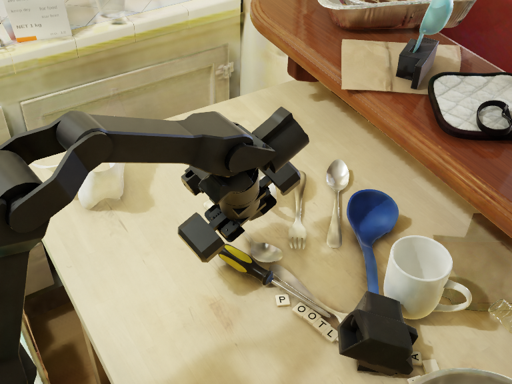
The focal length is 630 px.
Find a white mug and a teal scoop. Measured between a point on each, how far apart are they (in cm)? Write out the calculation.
White mug: pixel (420, 283), depth ~ 82.2 cm
Teal scoop: pixel (439, 11), depth ~ 97.3 cm
Gap across the image ~ 40.3 cm
Depth gap = 97.3 - 82.2 = 15.1 cm
Straight-line distance = sqrt(gap across the image**2 + depth gap**2) = sqrt(40.3**2 + 15.1**2) = 43.0 cm
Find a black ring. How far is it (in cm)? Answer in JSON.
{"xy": [497, 104], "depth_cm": 96.9}
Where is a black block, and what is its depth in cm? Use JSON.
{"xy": [374, 317], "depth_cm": 81.3}
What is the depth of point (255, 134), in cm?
78.1
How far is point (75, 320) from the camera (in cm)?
201.2
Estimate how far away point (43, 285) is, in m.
1.857
